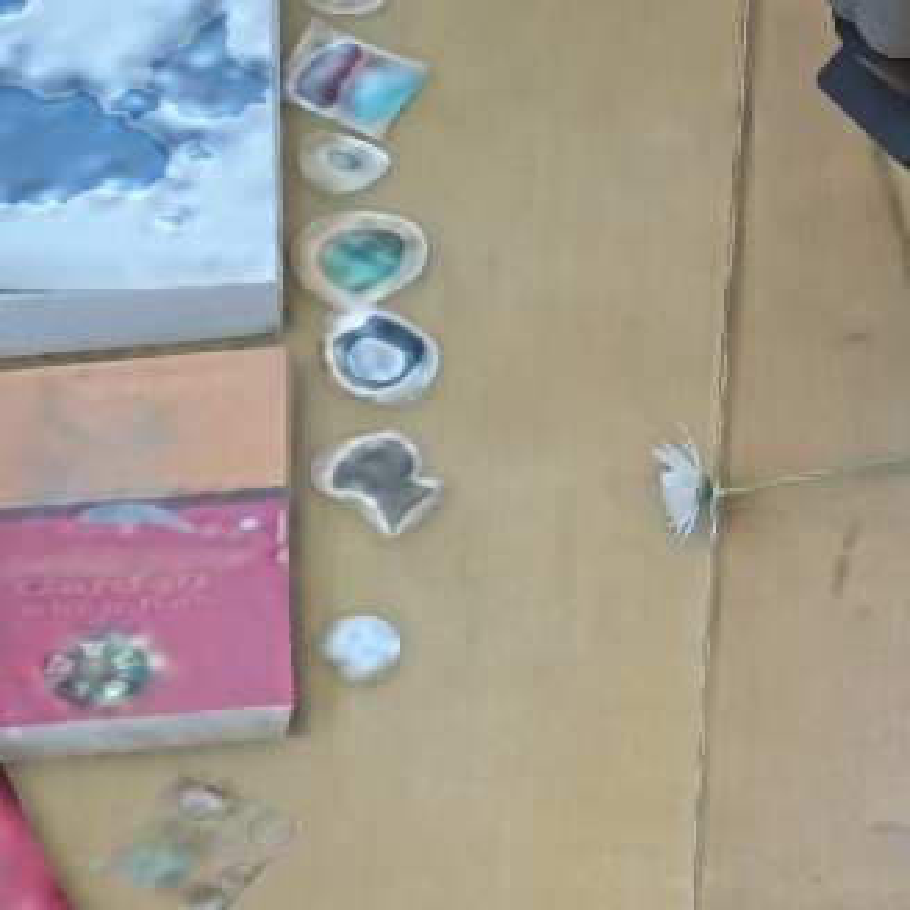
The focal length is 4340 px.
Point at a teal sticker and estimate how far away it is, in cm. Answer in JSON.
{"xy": [359, 270], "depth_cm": 211.3}
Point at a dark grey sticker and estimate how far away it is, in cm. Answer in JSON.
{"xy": [367, 473], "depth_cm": 202.8}
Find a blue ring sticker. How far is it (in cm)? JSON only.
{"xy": [375, 367], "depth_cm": 207.1}
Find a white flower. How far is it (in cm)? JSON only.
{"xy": [686, 484], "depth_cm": 197.1}
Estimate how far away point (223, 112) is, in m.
2.14
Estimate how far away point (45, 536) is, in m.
1.98
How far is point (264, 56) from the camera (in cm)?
216.5
